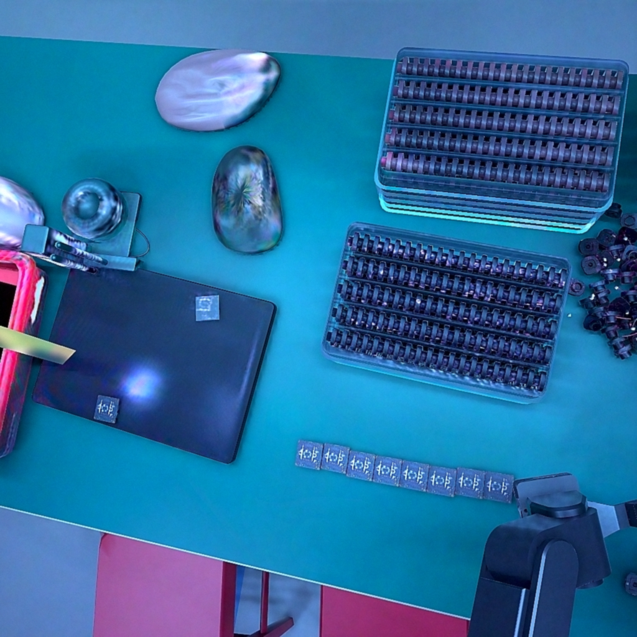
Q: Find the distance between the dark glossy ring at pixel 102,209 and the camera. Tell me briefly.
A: The dark glossy ring at pixel 102,209 sits about 94.6 cm away.
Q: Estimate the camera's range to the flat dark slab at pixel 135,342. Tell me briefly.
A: The camera is 95.3 cm from the flat dark slab at pixel 135,342.
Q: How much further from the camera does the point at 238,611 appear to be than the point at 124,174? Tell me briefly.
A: 61.6 cm behind.
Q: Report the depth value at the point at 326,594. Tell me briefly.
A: It's roughly 116.0 cm from the lens.
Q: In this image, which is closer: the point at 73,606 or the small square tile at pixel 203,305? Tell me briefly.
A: The small square tile at pixel 203,305, I think.
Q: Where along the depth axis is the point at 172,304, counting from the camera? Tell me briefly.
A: About 95.0 cm.
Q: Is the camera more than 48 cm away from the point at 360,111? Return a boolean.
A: True
